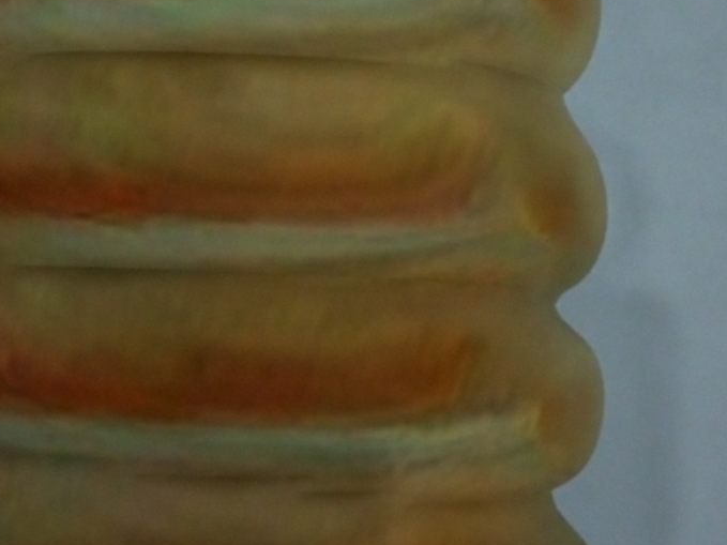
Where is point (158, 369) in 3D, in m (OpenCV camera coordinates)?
(-0.017, 0.008, 0.135)

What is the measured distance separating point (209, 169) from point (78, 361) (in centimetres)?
1.9

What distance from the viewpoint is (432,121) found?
0.462 feet

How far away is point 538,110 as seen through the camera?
150 millimetres

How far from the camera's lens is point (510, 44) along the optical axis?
148 millimetres

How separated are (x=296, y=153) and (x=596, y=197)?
0.035 meters

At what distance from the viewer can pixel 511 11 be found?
14.7cm

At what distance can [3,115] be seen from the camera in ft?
0.463

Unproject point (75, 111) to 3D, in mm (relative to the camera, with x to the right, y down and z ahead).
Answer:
(-25, -14, 138)

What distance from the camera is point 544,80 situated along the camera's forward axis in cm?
15.5

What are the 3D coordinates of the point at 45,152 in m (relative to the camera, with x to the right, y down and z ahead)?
(-0.027, -0.010, 0.138)

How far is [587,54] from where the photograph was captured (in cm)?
16.0

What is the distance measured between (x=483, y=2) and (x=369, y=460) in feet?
0.136

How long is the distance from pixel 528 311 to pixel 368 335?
19 mm

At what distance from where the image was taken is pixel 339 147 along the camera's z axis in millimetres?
137

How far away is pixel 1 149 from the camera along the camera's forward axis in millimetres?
140
